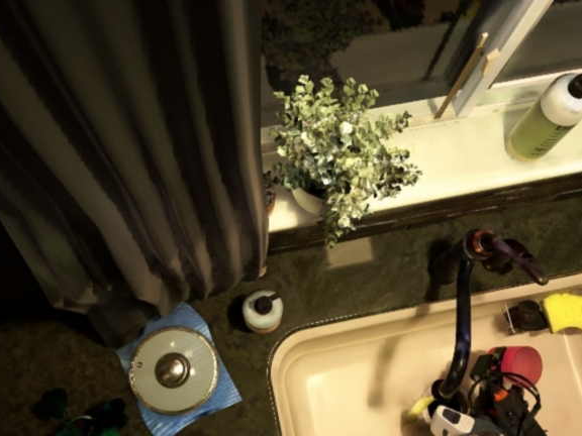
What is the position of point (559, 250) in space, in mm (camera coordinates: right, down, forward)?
(519, 64, 1233)

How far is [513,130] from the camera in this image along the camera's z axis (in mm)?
954

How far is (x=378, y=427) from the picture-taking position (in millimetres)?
1335

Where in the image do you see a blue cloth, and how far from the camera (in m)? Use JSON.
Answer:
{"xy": [171, 425], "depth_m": 1.108}

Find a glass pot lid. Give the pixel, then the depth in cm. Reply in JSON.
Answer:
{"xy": [170, 374], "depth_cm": 107.9}

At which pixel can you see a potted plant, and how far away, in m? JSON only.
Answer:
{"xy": [319, 175], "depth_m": 0.775}

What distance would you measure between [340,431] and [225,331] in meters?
0.363

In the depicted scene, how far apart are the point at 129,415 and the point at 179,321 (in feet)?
0.588

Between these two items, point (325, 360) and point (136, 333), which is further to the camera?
point (325, 360)

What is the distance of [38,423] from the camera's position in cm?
110.1

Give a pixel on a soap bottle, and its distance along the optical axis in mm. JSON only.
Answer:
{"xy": [528, 143], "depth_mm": 921}

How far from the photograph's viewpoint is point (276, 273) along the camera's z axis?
3.920 ft

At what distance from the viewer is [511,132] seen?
0.963 m

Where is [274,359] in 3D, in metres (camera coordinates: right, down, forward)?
(-0.031, 0.261, 1.175)

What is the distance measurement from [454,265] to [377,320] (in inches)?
7.89

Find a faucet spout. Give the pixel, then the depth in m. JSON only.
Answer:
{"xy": [443, 395], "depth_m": 0.932}

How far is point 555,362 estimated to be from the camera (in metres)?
1.390

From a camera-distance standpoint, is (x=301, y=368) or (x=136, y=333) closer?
(x=136, y=333)

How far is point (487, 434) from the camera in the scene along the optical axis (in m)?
0.971

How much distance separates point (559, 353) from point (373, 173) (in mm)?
851

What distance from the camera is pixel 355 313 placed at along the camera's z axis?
1.180m
